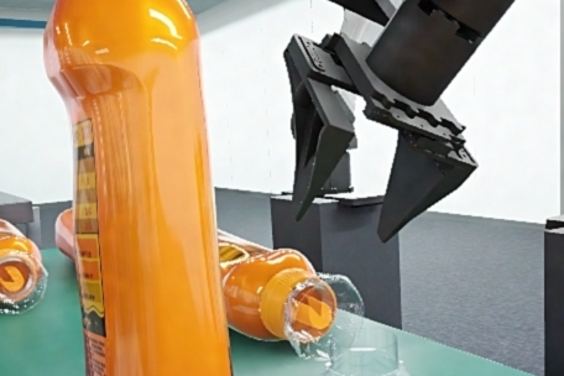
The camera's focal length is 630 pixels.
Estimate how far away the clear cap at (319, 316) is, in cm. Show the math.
Physical size ≈ 6.2 cm
Endpoints: (288, 338), (357, 290)
Size in pixels = sqrt((357 - 288)^2 + (338 - 290)^2) = 84 px
Distance = focal length * physical size / size in pixels = 630 * 6.2 / 84 = 46.5 cm
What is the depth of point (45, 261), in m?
0.930
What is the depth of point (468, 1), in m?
0.368
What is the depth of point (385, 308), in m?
0.950
